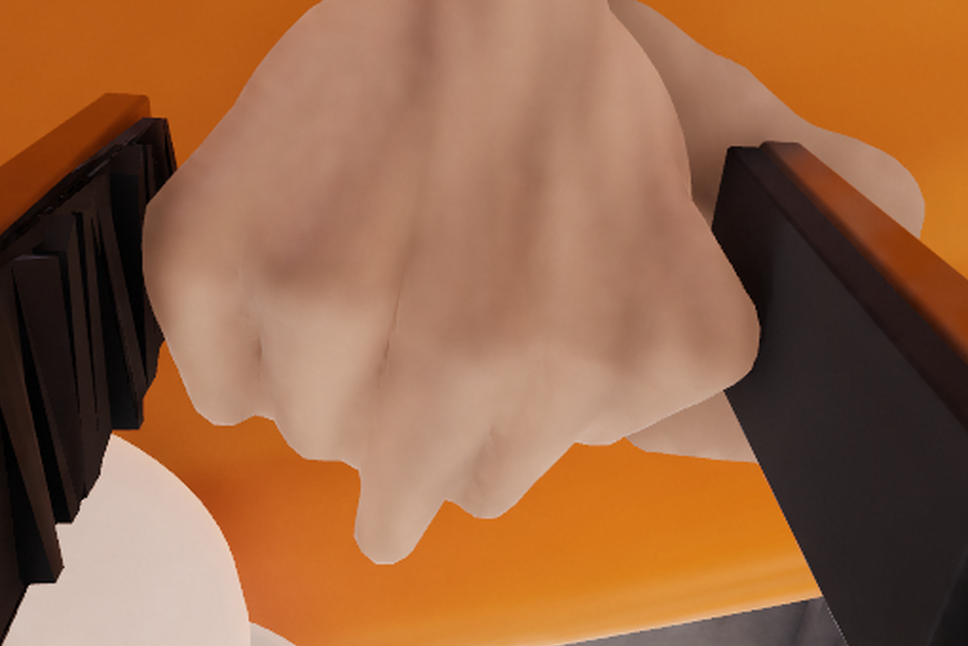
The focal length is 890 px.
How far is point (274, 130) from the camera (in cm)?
6.8
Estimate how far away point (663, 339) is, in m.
0.07
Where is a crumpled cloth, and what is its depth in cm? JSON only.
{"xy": [545, 242], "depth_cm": 7.1}
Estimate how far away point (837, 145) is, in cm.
8.2
